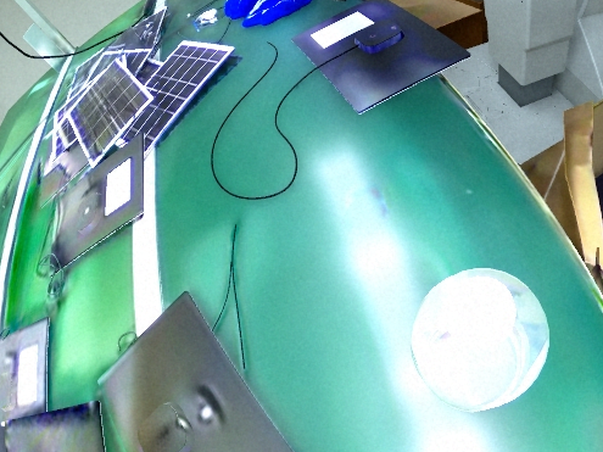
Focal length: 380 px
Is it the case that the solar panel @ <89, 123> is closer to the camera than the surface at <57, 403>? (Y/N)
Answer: N
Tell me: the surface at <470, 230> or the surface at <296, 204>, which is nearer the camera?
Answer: surface at <470, 230>
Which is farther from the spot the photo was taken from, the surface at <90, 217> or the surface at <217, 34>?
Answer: surface at <217, 34>
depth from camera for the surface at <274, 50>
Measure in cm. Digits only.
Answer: 56.7
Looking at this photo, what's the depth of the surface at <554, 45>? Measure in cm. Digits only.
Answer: 71.6
